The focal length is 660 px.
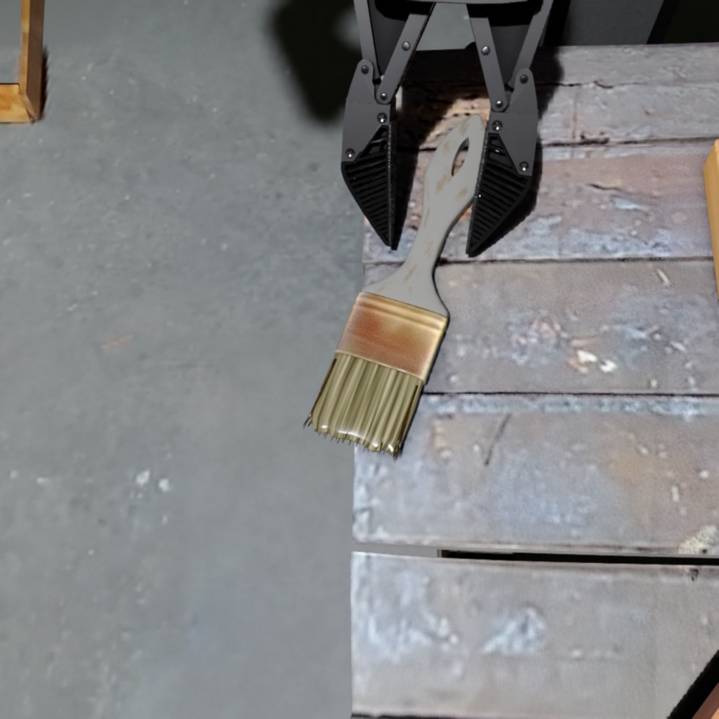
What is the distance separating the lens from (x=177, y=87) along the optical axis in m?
1.529

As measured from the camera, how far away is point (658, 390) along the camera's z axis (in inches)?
13.61

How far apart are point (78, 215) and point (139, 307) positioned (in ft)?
0.924

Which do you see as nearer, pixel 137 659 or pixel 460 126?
pixel 460 126

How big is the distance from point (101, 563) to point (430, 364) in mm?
994

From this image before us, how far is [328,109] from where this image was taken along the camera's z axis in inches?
57.89

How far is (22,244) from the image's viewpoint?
1.401 m

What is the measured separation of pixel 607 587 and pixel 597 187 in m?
0.228

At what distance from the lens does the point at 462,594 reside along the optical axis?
317 millimetres

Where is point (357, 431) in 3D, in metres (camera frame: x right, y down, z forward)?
(-0.001, 0.037, 0.339)

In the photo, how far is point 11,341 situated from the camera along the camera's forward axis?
1317mm

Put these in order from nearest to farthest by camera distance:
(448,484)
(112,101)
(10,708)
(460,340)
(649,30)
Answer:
(448,484) → (460,340) → (649,30) → (10,708) → (112,101)

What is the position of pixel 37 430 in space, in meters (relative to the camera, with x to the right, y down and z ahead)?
(-0.610, 0.134, 1.243)

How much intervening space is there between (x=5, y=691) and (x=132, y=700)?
21.7cm

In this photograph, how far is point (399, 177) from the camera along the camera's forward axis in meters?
0.409

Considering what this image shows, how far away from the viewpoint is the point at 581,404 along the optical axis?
13.62 inches

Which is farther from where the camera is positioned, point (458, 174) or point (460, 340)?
point (458, 174)

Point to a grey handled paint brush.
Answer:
(360,391)
